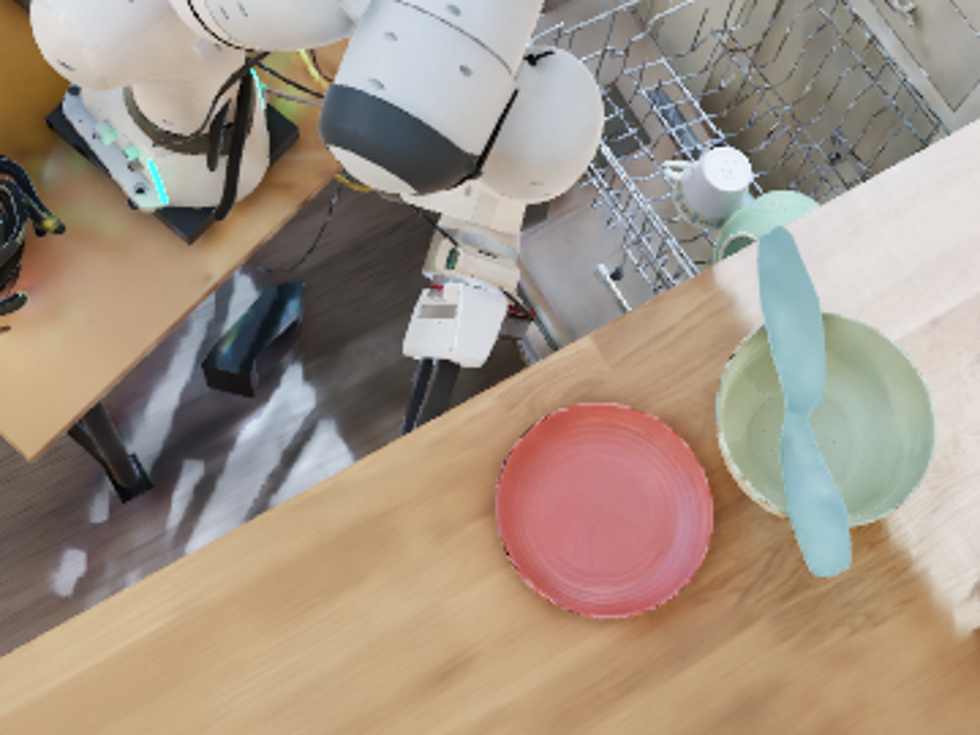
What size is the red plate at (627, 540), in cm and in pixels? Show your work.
Real size ≈ 19.5 cm
Edge pixels: (495, 510), (712, 510)
Apparent size = 712 − 495 = 217 px
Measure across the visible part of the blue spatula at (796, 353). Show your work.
Real size ≈ 31.5 cm
Edge pixels: (780, 226), (825, 576)
Apparent size = √((825 − 780)² + (576 − 226)²) = 353 px
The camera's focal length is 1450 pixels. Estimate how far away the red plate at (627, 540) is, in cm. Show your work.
Distance from the camera = focal length × real size ÷ apparent size = 1450 × 19.5 ÷ 217 = 130.3 cm
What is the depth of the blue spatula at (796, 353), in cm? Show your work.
Distance from the camera = focal length × real size ÷ apparent size = 1450 × 31.5 ÷ 353 = 129.4 cm
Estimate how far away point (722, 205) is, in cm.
162.7
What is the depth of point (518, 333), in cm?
144.0
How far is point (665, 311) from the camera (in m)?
1.374
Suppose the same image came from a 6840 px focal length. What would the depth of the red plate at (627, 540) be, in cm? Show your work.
Distance from the camera = focal length × real size ÷ apparent size = 6840 × 19.5 ÷ 217 = 614.7 cm
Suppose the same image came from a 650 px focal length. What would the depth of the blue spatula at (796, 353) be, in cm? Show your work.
Distance from the camera = focal length × real size ÷ apparent size = 650 × 31.5 ÷ 353 = 58.0 cm
